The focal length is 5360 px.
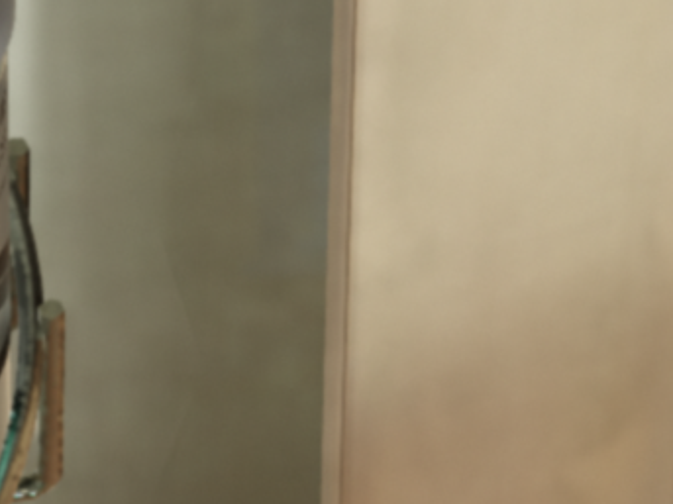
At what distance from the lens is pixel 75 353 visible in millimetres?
831

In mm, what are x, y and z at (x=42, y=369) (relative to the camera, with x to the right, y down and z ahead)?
(-36, 14, 658)

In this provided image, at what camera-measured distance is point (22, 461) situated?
0.65 m

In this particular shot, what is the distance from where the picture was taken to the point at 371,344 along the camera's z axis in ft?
2.26

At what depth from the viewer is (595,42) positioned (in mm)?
654

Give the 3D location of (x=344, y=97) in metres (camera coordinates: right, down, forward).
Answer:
(0.001, -0.019, 0.665)

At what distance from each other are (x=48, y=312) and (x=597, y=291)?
0.241 feet

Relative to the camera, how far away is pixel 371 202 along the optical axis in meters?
0.67

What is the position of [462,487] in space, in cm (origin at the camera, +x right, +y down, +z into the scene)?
(1.7, 3.1, 71.0)

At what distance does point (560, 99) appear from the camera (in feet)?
2.17

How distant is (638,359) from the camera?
696 mm

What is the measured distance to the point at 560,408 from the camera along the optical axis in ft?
2.30

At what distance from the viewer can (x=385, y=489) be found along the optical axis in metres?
0.71
